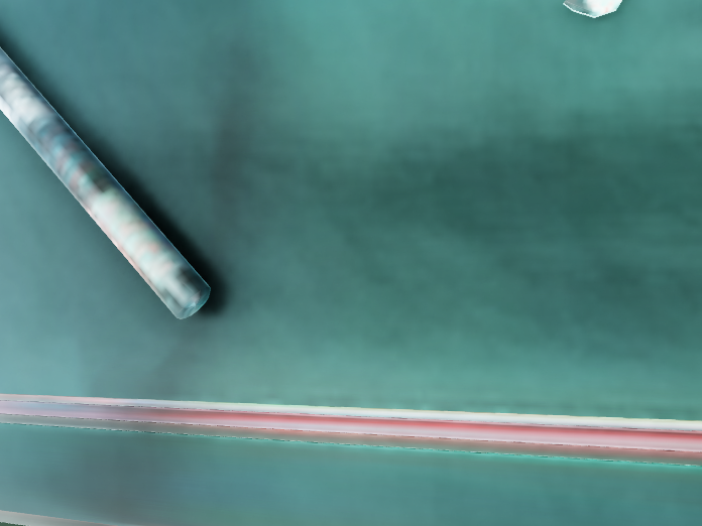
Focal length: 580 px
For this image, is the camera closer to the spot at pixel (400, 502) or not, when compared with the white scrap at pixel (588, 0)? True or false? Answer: False
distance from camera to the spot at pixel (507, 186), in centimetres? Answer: I'd estimate 15 cm.
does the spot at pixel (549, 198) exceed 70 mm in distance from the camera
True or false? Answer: True
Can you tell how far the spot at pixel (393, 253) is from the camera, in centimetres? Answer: Looks like 16 cm.
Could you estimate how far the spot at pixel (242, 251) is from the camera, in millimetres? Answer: About 172 mm from the camera.
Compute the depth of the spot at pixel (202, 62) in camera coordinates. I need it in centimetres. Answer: It's 17 cm away.
